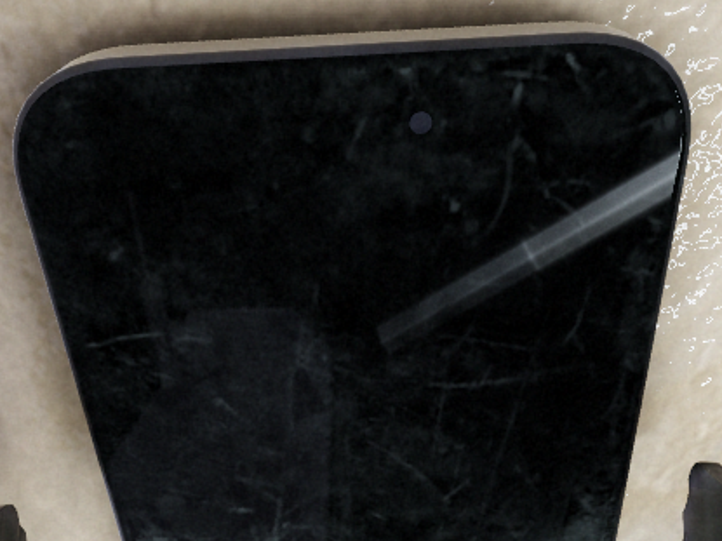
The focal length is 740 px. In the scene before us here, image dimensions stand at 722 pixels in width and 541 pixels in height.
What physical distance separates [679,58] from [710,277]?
3.0cm

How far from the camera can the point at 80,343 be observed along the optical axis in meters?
0.088

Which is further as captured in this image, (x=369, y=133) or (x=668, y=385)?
(x=668, y=385)

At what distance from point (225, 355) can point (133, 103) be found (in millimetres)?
31

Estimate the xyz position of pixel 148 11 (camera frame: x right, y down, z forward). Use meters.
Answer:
(-0.023, -0.028, 0.081)

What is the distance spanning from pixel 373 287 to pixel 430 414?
2.0 centimetres

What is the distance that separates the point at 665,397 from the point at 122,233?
0.079 meters

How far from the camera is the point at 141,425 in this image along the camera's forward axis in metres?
0.094

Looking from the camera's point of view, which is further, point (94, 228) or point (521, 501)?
point (521, 501)

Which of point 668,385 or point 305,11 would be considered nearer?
point 305,11

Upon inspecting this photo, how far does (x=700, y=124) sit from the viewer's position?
0.089 metres

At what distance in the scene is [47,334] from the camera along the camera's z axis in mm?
99

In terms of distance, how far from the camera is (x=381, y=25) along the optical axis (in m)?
0.083

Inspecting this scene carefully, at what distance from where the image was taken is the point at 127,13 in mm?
81

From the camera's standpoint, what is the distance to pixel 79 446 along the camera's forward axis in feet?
0.354

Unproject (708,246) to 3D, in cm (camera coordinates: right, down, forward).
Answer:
(4.5, -0.3, 9.7)

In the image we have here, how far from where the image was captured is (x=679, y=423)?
0.111 m
